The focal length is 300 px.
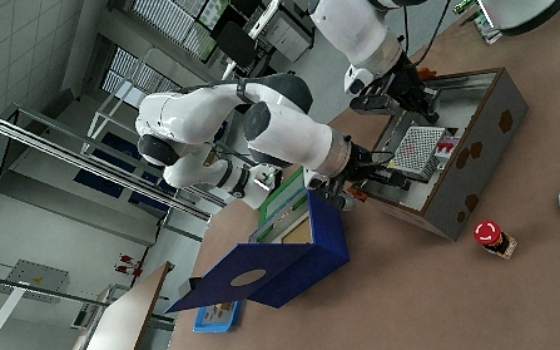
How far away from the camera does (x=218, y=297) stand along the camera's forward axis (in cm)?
73.2

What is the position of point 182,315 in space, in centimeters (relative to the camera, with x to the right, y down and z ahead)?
(-47.0, 69.4, 148.7)

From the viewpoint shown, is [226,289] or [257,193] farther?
[257,193]

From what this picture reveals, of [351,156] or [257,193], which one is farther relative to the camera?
[257,193]

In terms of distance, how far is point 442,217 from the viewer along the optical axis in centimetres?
49.4

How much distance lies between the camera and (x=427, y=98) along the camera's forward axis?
55.6 centimetres

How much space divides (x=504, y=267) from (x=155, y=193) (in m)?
1.67

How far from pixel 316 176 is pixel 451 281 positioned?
31.5 cm

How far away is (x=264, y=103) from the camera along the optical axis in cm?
48.9

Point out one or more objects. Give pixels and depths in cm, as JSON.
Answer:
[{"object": "blue box", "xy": [273, 257], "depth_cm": 64.6}, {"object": "blue tray", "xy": [233, 318], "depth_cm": 102.7}]

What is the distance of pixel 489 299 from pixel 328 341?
0.37 m

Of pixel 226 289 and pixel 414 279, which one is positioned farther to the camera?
pixel 226 289

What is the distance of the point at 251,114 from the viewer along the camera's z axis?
51.5 cm

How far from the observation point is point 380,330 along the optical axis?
22.16 inches

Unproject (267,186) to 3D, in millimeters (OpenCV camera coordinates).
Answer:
(-45, 52, 1275)

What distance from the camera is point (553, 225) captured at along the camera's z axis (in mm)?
406

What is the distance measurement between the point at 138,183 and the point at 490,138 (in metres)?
1.66

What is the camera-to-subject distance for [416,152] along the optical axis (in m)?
0.61
